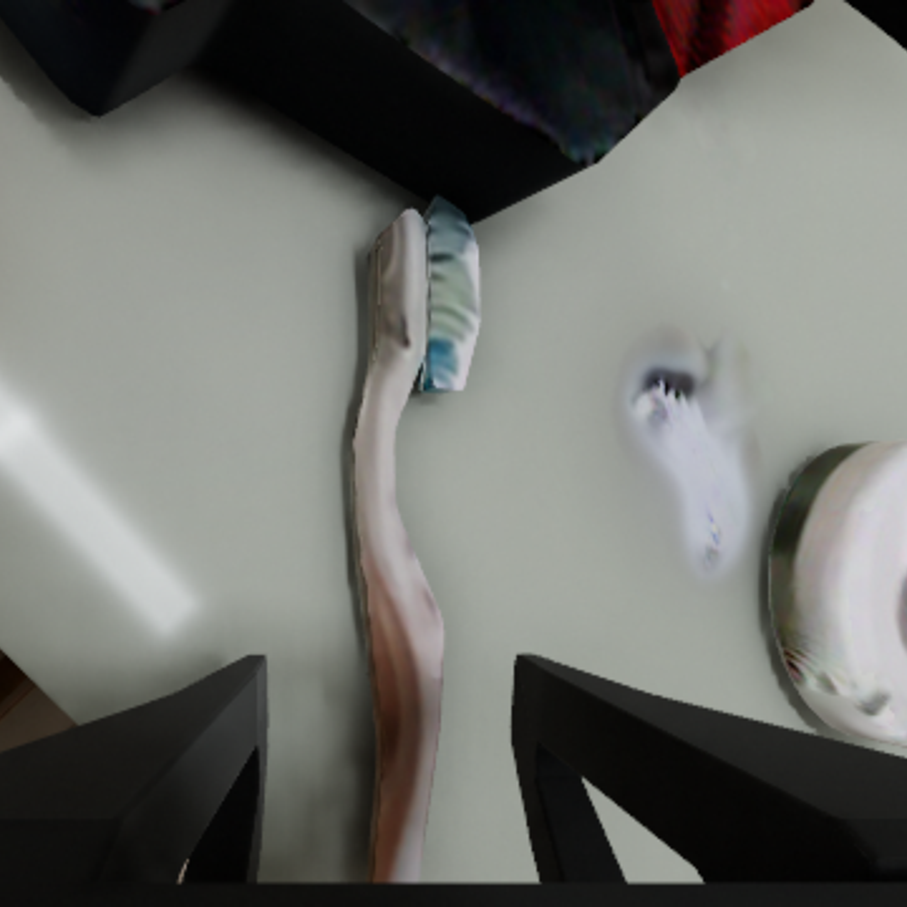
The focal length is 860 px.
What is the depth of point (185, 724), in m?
0.08
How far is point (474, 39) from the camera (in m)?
0.12
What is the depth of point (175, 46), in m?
0.12
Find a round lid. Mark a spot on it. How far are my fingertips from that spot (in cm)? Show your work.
Where the fingertips would meet: at (390, 694), depth ~ 12.7 cm
Round lid: at (895, 568), depth ~ 18.5 cm
Forward = object depth - fingertip depth = 18.5 - 12.7 = 5.8 cm
Right of the fingertips ~ 11.3 cm
Down from the fingertips ~ -1.1 cm
Total distance = sqrt(forward**2 + right**2 + down**2) = sqrt(5.8**2 + 11.3**2 + (-1.1)**2) = 12.7 cm
